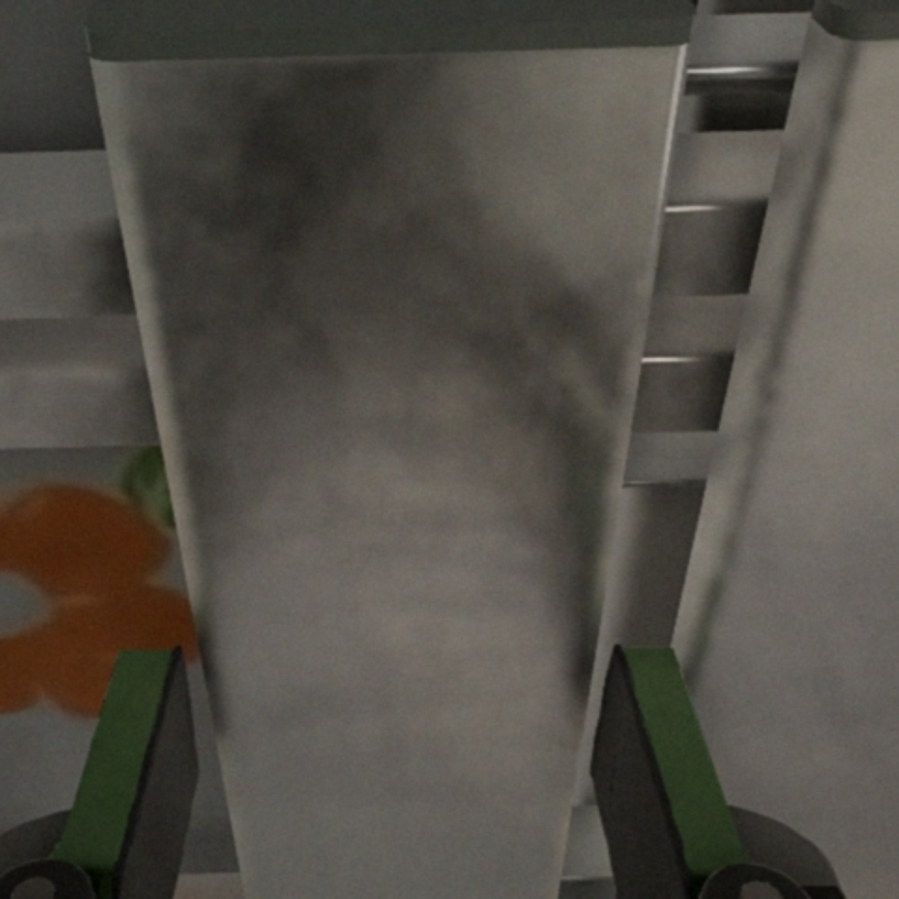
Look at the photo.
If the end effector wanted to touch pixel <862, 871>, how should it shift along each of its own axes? 8.1 cm to the right / 4.8 cm down / 0.7 cm forward
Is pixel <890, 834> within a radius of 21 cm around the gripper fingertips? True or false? true
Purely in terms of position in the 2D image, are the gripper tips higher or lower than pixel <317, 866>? higher
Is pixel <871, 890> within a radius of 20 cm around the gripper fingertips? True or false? true
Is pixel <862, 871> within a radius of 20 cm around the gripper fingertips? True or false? true
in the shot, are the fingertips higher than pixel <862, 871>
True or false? true
